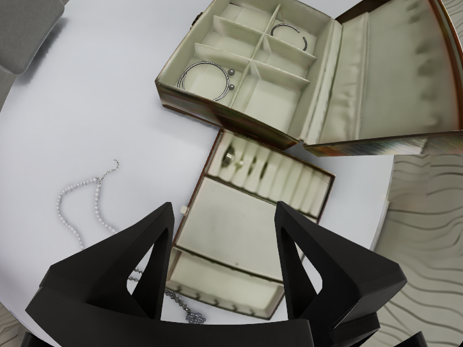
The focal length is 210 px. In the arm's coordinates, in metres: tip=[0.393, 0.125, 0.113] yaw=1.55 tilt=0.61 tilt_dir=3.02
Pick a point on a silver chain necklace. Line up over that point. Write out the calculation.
Silver chain necklace: at (198, 318)
Spot straight below the gripper: (216, 198)
Gap right in the image ≈ -0.025 m
Gap up in the image ≈ -0.177 m
Image right, in the arm's axes = (cos(yaw), sin(yaw)) = (cos(1.55), sin(1.55)) = (0.021, 1.000)
Image up, in the arm's axes = (-sin(yaw), cos(yaw)) = (-1.000, 0.021)
Move = gap right × image right + gap up × image up = -0.025 × (0.021, 1.000) + (-0.177) × (-1.000, 0.021) = (0.176, -0.029) m
Goal = tip + move = (0.393, 0.125) + (0.176, -0.029) = (0.569, 0.096) m
Distance to move = √(0.176² + (-0.029)²) = 0.178 m
Lined up already (within 0.02 m)? 0.178 ≥ 0.02, so no
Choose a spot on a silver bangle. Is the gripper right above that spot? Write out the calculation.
Silver bangle: at (229, 87)
Spot straight below the gripper: (216, 198)
Gap right in the image ≈ 0.019 m
Gap up in the image ≈ 0.145 m
Image right, in the arm's axes = (cos(yaw), sin(yaw)) = (cos(1.55), sin(1.55)) = (0.021, 1.000)
Image up, in the arm's axes = (-sin(yaw), cos(yaw)) = (-1.000, 0.021)
Move = gap right × image right + gap up × image up = 0.019 × (0.021, 1.000) + 0.145 × (-1.000, 0.021) = (-0.145, 0.022) m
Goal = tip + move = (0.393, 0.125) + (-0.145, 0.022) = (0.248, 0.147) m
Distance to move = √((-0.145)² + 0.022²) = 0.147 m
Lined up (within 0.02 m)? 0.147 ≥ 0.02, so no
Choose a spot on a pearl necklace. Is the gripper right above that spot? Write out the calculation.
Pearl necklace: at (73, 231)
Spot straight below the gripper: (216, 198)
Gap right in the image ≈ -0.207 m
Gap up in the image ≈ -0.058 m
Image right, in the arm's axes = (cos(yaw), sin(yaw)) = (cos(1.55), sin(1.55)) = (0.021, 1.000)
Image up, in the arm's axes = (-sin(yaw), cos(yaw)) = (-1.000, 0.021)
Move = gap right × image right + gap up × image up = -0.207 × (0.021, 1.000) + (-0.058) × (-1.000, 0.021) = (0.054, -0.208) m
Goal = tip + move = (0.393, 0.125) + (0.054, -0.208) = (0.447, -0.083) m
Distance to move = √(0.054² + (-0.208)²) = 0.215 m
Lined up (within 0.02 m)? 0.215 ≥ 0.02, so no
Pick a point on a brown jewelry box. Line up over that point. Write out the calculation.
Brown jewelry box: at (362, 61)
Spot straight below the gripper: (216, 198)
Gap right in the image ≈ 0.166 m
Gap up in the image ≈ 0.148 m
Image right, in the arm's axes = (cos(yaw), sin(yaw)) = (cos(1.55), sin(1.55)) = (0.021, 1.000)
Image up, in the arm's axes = (-sin(yaw), cos(yaw)) = (-1.000, 0.021)
Move = gap right × image right + gap up × image up = 0.166 × (0.021, 1.000) + 0.148 × (-1.000, 0.021) = (-0.145, 0.169) m
Goal = tip + move = (0.393, 0.125) + (-0.145, 0.169) = (0.248, 0.294) m
Distance to move = √((-0.145)² + 0.169²) = 0.223 m
Lined up already (within 0.02 m)? 0.223 ≥ 0.02, so no
